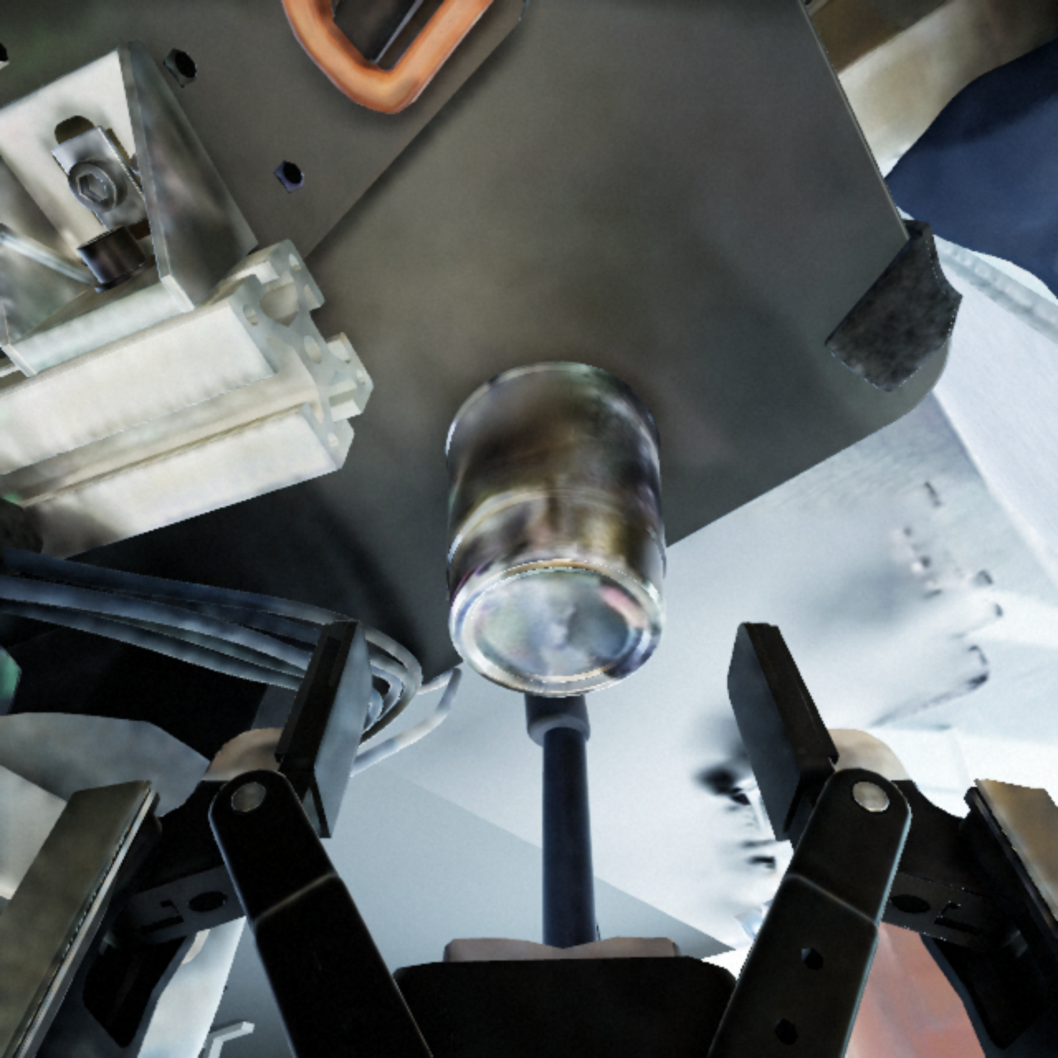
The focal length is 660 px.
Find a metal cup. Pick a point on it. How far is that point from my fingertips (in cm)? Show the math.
Where the fingertips would meet: pixel (547, 617), depth ≈ 15.2 cm
Metal cup: pixel (562, 589), depth ≈ 14.0 cm
Forward = object depth - fingertip depth = 14.0 - 15.2 = -1.2 cm
Right of the fingertips ≈ 0.3 cm
Down from the fingertips ≈ -0.7 cm
Distance = √(forward² + right² + down²) = √((-1.2)² + 0.3² + (-0.7)²) = 1.4 cm
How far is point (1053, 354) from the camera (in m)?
0.49
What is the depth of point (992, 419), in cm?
86.2
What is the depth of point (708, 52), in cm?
13.7
